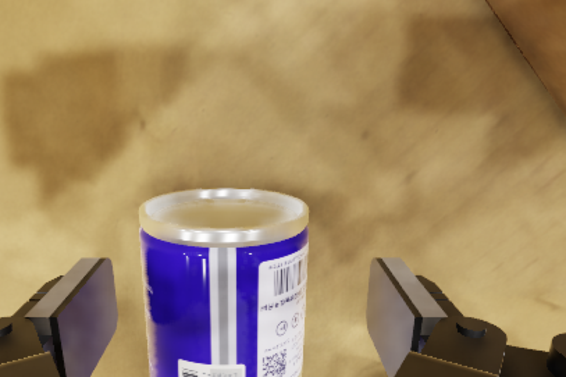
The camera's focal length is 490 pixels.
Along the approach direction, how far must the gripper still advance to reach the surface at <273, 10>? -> approximately 25 millimetres
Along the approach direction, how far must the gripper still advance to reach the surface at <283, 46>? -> approximately 25 millimetres
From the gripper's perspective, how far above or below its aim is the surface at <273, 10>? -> 72 millimetres up
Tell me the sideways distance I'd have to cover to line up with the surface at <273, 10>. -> 9 millimetres right
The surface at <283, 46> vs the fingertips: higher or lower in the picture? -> higher
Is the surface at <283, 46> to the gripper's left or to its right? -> right
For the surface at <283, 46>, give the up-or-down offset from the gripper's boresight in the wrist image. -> 63 millimetres up
